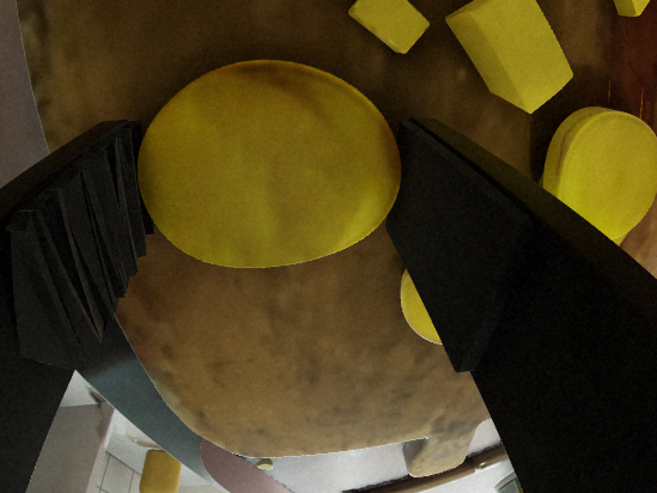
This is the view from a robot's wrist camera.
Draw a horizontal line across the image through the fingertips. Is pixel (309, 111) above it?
Yes.

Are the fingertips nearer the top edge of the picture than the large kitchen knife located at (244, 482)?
Yes.

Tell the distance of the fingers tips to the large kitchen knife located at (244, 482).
The gap is 28.1 cm.

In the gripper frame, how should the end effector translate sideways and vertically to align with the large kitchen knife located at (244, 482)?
You'd move 2.7 cm left and 27.7 cm down.

